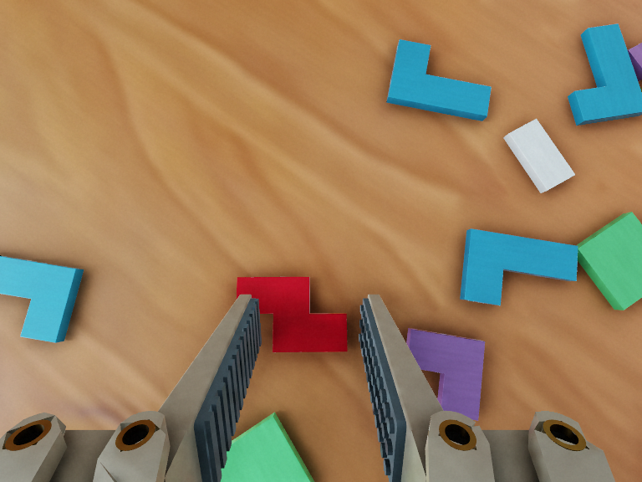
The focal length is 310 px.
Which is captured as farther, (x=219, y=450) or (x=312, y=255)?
(x=312, y=255)

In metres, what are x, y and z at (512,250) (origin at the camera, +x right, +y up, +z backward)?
(0.080, -0.004, -0.129)

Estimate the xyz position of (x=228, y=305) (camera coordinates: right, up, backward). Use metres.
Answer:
(-0.039, -0.027, -0.131)

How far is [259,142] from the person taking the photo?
0.465 ft

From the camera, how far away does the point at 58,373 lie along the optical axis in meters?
0.127

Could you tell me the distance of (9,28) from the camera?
15.0 centimetres

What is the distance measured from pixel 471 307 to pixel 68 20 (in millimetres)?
231

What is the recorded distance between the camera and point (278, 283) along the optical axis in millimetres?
127

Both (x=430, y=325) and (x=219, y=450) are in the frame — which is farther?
(x=430, y=325)

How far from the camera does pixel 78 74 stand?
0.147 m

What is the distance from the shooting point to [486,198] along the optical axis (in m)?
0.138

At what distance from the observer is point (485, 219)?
13.7 cm

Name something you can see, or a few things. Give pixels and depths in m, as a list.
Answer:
- red zigzag block [288,301]: 0.126 m
- white block [532,160]: 0.135 m

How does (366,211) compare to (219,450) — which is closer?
(219,450)

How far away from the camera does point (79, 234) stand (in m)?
0.135

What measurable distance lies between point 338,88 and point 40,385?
0.588 ft

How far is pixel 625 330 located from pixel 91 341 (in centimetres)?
22.2

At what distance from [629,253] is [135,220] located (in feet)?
0.688
